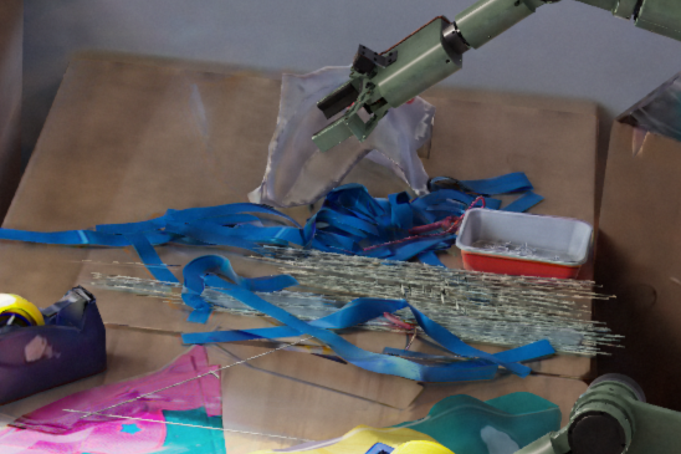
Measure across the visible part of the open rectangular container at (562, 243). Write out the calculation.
Actual size ≈ 17.1 cm
Edge pixels: (456, 237), (589, 251)
Apparent size = sqrt((589 - 456)^2 + (251 - 237)^2) = 134 px
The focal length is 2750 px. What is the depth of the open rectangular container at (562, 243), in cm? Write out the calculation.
Distance = focal length * actual size / apparent size = 2750 * 17.1 / 134 = 350.9 cm
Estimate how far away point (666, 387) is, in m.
3.627
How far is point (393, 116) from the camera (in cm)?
367.8
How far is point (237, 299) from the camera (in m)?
3.446
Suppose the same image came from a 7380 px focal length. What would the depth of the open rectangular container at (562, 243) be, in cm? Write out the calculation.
Distance = focal length * actual size / apparent size = 7380 * 17.1 / 134 = 941.8 cm
